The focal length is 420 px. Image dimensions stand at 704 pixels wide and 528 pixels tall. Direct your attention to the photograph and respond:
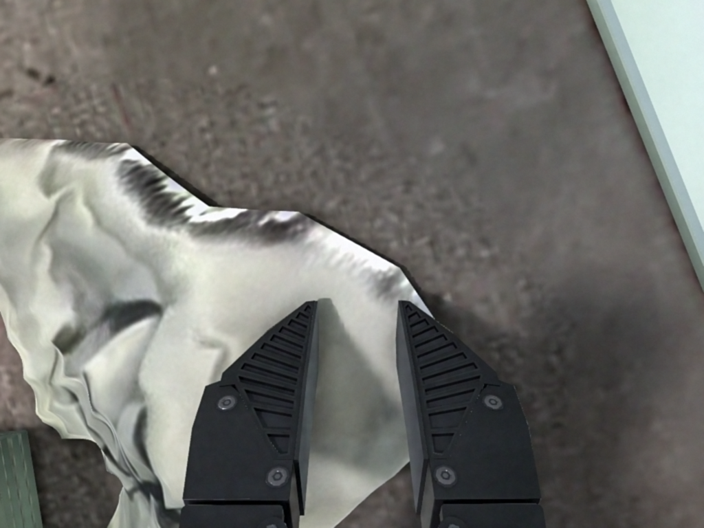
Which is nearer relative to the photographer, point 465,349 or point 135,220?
point 465,349

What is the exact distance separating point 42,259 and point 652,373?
26.6 centimetres

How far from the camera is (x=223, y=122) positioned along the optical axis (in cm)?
19.4

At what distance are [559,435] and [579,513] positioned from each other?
0.118ft

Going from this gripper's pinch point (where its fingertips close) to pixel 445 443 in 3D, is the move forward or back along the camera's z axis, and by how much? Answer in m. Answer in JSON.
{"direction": "back", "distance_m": 0.057}

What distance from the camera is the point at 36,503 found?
8.29 inches

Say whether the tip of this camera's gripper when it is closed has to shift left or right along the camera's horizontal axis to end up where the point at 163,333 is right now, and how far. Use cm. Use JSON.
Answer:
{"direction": "left", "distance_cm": 7.5}

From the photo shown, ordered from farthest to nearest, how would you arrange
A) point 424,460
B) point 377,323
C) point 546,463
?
point 546,463 → point 377,323 → point 424,460

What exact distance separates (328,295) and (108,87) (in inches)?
5.72

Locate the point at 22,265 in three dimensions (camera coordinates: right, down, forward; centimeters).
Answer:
(-14.3, 0.0, 18.3)

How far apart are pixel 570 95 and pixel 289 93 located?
0.399 feet

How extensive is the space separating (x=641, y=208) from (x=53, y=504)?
12.18 inches

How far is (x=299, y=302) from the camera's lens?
0.17 m

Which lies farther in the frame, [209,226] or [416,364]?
[209,226]

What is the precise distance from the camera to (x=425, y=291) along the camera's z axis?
7.43 inches

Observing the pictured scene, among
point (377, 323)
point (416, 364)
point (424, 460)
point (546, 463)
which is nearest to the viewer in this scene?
point (424, 460)

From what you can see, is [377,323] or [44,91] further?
[44,91]

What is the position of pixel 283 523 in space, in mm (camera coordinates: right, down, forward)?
(-14, 55, 89)

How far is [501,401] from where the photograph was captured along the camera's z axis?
0.12m

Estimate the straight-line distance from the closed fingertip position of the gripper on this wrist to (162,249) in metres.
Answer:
0.09

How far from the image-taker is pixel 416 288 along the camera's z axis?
0.19m

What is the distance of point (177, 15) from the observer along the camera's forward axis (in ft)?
0.63

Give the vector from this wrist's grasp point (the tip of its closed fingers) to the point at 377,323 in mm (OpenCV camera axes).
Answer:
(8, -2, 3)

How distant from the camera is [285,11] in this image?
7.42 inches

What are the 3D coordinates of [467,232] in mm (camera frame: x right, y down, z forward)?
(51, -14, 186)

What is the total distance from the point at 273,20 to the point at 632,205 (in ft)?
0.57

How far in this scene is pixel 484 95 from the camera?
182 mm
